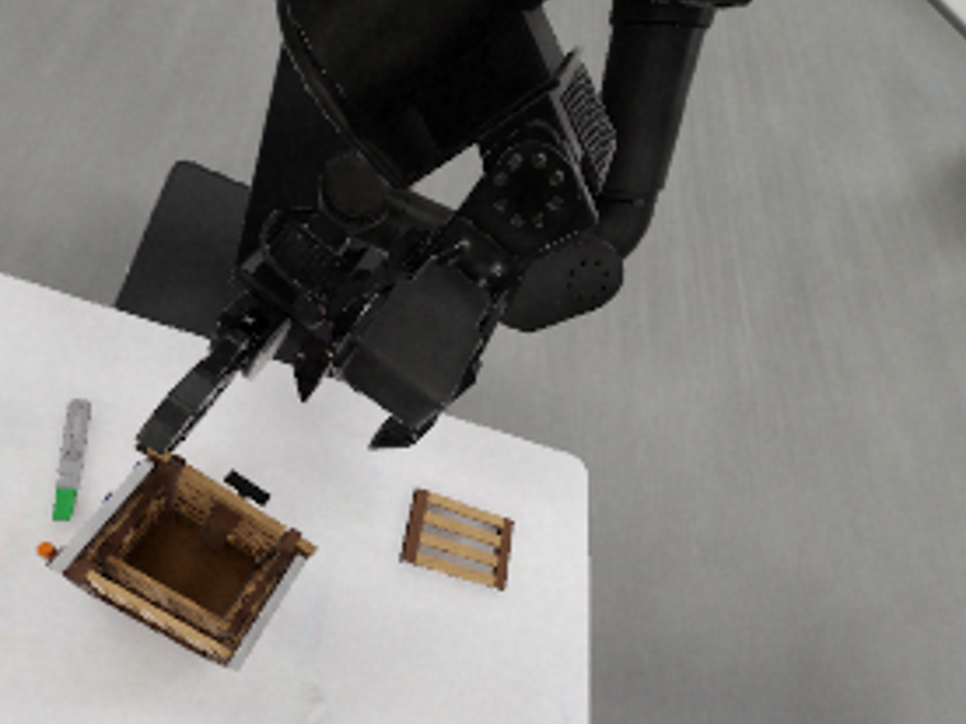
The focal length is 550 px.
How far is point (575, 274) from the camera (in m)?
0.57
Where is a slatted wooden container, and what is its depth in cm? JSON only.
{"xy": [201, 547], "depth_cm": 58.9}
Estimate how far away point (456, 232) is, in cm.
24.5
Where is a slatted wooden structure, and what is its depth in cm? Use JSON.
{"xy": [418, 512], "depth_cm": 76.6}
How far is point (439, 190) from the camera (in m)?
2.09
